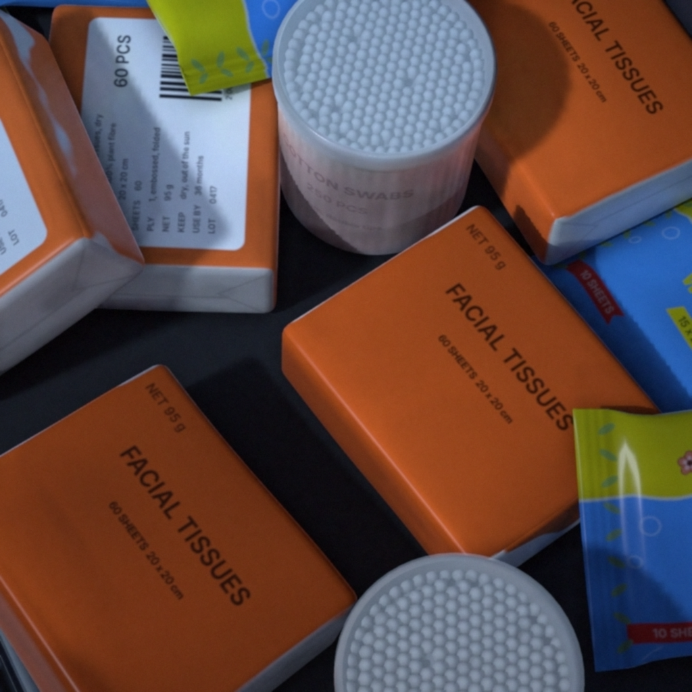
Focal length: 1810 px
1. What's the distance between the white swab tub at (327, 78) and the orange tissue pack at (498, 372)? Answer in a sentence.
Measured in 3D, the distance from the white swab tub at (327, 78) to the orange tissue pack at (498, 372) is 11.6 cm.
2. In the actual world, the point at (424, 486) is how far from the point at (128, 13)? Answer in a sentence.
The point at (424, 486) and the point at (128, 13) sit about 21.4 cm from each other.
3. i need the depth for the white swab tub at (327, 78)
Answer in a sentence.
From the lens, the white swab tub at (327, 78) is about 61.6 cm away.
4. Estimate the distance that separates the point at (136, 185) and the point at (231, 643). Answer in a sentence.
From the point at (136, 185) to the point at (231, 643) it is 17.0 cm.
5. How far is the point at (27, 537) from the point at (163, 466)? Answer in a sentence.
The distance separating the point at (27, 537) and the point at (163, 466) is roughly 5.2 cm.
